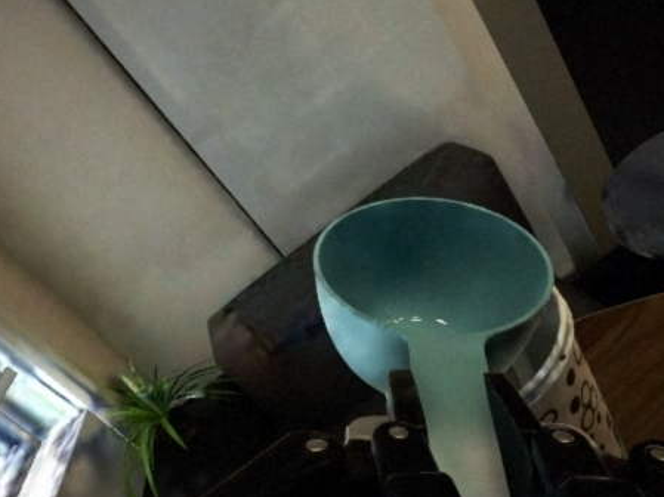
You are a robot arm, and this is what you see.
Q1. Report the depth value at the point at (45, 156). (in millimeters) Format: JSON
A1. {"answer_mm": 1503}

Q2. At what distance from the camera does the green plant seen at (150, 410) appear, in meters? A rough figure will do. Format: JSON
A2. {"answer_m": 1.43}

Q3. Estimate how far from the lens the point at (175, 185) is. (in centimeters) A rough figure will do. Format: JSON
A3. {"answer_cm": 159}

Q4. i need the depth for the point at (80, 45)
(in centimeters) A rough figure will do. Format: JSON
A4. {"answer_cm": 143}

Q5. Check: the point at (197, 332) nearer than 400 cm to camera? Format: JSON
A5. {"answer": true}

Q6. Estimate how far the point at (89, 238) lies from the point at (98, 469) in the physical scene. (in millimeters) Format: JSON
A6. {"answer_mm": 648}

